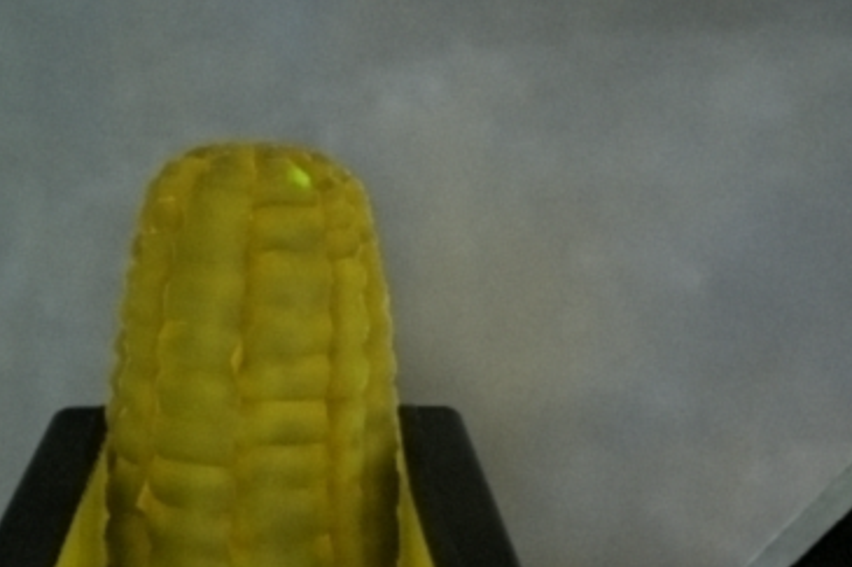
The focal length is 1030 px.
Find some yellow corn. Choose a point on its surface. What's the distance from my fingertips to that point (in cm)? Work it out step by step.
Where the fingertips would meet: at (257, 497), depth ≈ 10.9 cm
Yellow corn: at (211, 446), depth ≈ 8.7 cm
Forward = object depth - fingertip depth = 8.7 - 10.9 = -2.2 cm
Right of the fingertips ≈ -0.3 cm
Down from the fingertips ≈ -1.0 cm
Total distance = √(forward² + right² + down²) = √((-2.2)² + (-0.3)² + (-1.0)²) = 2.4 cm
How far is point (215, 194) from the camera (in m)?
0.090
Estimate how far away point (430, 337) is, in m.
0.136
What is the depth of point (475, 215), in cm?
13.4
